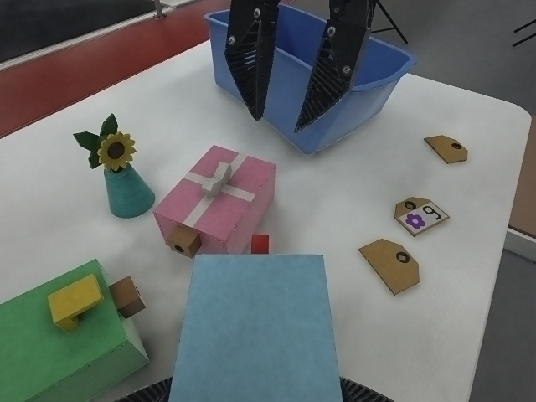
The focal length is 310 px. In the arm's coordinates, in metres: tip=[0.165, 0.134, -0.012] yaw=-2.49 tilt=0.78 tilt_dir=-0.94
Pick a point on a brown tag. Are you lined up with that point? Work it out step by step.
Brown tag: pixel (374, 255)
Where the gripper would land, going straight down: (258, 370)
Offset right in the image ≈ 0.113 m
Offset up in the image ≈ 0.114 m
Image right, in the arm's axes = (cos(yaw), sin(yaw)) = (cos(-2.49), sin(-2.49)) = (-0.795, -0.606)
Image up, in the arm's axes = (-sin(yaw), cos(yaw)) = (0.606, -0.795)
Move = offset right · image right + offset up · image up = 0.113 · (-0.795, -0.606) + 0.114 · (0.606, -0.795) = (-0.021, -0.159) m
New position = tip + move = (0.165, 0.134) + (-0.021, -0.159) = (0.144, -0.025) m
Distance to move = √((-0.021)² + (-0.159)²) = 0.160 m
Lined up (within 0.02 m)? 0.160 ≥ 0.02, so no
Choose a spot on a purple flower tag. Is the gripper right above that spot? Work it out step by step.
Purple flower tag: pixel (435, 215)
Where the gripper would land, going straight down: (258, 370)
Offset right in the image ≈ 0.191 m
Offset up in the image ≈ 0.165 m
Image right, in the arm's axes = (cos(yaw), sin(yaw)) = (cos(-2.49), sin(-2.49)) = (-0.795, -0.606)
Image up, in the arm's axes = (-sin(yaw), cos(yaw)) = (0.606, -0.795)
Move = offset right · image right + offset up · image up = 0.191 · (-0.795, -0.606) + 0.165 · (0.606, -0.795) = (-0.052, -0.247) m
New position = tip + move = (0.165, 0.134) + (-0.052, -0.247) = (0.113, -0.113) m
Distance to move = √((-0.052)² + (-0.247)²) = 0.252 m
Lined up (within 0.02 m)? 0.252 ≥ 0.02, so no
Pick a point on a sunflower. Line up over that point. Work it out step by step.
Sunflower: pixel (105, 144)
Where the gripper would land, going straight down: (258, 370)
Offset right in the image ≈ -0.136 m
Offset up in the image ≈ 0.168 m
Image right, in the arm's axes = (cos(yaw), sin(yaw)) = (cos(-2.49), sin(-2.49)) = (-0.795, -0.606)
Image up, in the arm's axes = (-sin(yaw), cos(yaw)) = (0.606, -0.795)
Move = offset right · image right + offset up · image up = -0.136 · (-0.795, -0.606) + 0.168 · (0.606, -0.795) = (0.210, -0.051) m
New position = tip + move = (0.165, 0.134) + (0.210, -0.051) = (0.375, 0.083) m
Distance to move = √(0.210² + (-0.051)²) = 0.216 m
Lined up before moving (within 0.02 m)? 0.216 ≥ 0.02, so no
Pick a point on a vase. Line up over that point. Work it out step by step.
Vase: pixel (129, 198)
Where the gripper would land, going straight down: (258, 370)
Offset right in the image ≈ -0.137 m
Offset up in the image ≈ 0.168 m
Image right, in the arm's axes = (cos(yaw), sin(yaw)) = (cos(-2.49), sin(-2.49)) = (-0.795, -0.606)
Image up, in the arm's axes = (-sin(yaw), cos(yaw)) = (0.606, -0.795)
Move = offset right · image right + offset up · image up = -0.137 · (-0.795, -0.606) + 0.168 · (0.606, -0.795) = (0.211, -0.051) m
New position = tip + move = (0.165, 0.134) + (0.211, -0.051) = (0.376, 0.083) m
Distance to move = √(0.211² + (-0.051)²) = 0.217 m
Lined up before moving (within 0.02 m)? 0.217 ≥ 0.02, so no
